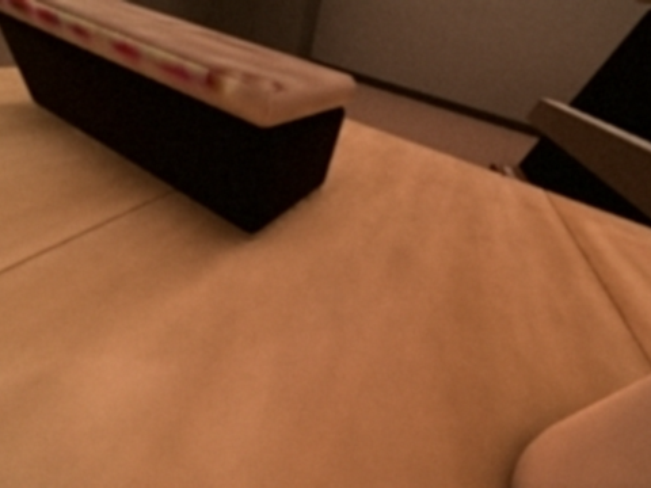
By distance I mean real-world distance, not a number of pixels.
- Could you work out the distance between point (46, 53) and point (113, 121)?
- 1.3 inches
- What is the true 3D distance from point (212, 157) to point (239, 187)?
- 0.4 inches
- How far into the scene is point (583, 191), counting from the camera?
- 46.6 inches
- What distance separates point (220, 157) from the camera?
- 2.5 inches
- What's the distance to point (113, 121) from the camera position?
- 2.9 inches
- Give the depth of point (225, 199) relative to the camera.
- 2.7 inches
